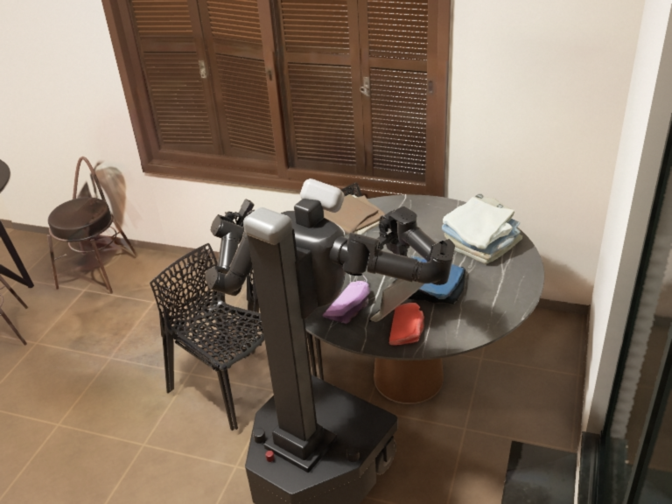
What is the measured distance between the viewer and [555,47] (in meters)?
3.477

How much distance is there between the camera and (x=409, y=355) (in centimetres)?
304.6

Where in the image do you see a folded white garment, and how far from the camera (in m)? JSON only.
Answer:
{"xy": [486, 213], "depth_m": 3.542}

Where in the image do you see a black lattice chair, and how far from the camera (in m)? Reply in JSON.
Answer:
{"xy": [224, 367], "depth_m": 3.505}

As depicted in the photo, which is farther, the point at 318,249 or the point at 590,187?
the point at 590,187

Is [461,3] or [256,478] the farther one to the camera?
[461,3]

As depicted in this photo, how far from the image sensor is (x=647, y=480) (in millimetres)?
1873

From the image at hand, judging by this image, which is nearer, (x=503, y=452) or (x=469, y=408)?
(x=503, y=452)

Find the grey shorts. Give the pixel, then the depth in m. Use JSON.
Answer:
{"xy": [400, 293], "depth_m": 3.109}

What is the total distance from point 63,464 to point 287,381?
1.434 metres

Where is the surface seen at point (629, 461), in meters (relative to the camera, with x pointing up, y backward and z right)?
(-0.639, -2.269, 0.895)

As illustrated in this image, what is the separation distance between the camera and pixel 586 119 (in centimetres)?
363.1

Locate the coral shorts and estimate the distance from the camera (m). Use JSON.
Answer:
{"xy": [402, 324], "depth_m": 3.153}

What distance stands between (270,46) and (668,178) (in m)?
2.310

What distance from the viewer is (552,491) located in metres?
3.138

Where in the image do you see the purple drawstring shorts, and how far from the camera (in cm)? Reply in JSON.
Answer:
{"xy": [353, 298], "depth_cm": 327.8}

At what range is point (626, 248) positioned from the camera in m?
2.622

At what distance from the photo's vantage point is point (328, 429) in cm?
335.9

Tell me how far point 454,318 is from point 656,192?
1064 mm

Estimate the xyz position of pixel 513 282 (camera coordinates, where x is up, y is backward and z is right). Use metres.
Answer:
(-0.137, -3.384, 0.806)

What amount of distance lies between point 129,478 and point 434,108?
93.84 inches

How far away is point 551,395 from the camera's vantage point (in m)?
3.829
